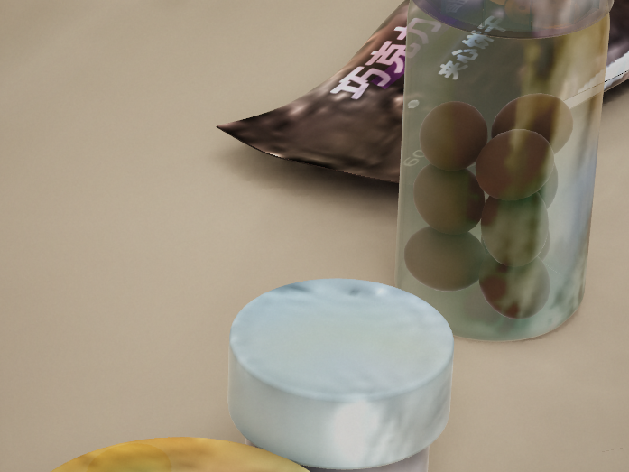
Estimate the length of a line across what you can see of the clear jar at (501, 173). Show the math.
True span ≈ 5.1 cm
Edges: (400, 167), (594, 180)
Span in pixels = √((594 − 400)² + (180 − 167)²) = 194 px
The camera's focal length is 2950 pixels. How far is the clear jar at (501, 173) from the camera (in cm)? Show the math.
Distance from the camera = focal length × true span ÷ span in pixels = 2950 × 5.1 ÷ 194 = 77.6 cm
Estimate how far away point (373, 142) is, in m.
0.840
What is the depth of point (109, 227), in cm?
82.3
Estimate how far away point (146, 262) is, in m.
0.808
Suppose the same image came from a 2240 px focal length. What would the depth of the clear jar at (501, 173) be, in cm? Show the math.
Distance from the camera = focal length × true span ÷ span in pixels = 2240 × 5.1 ÷ 194 = 58.9 cm
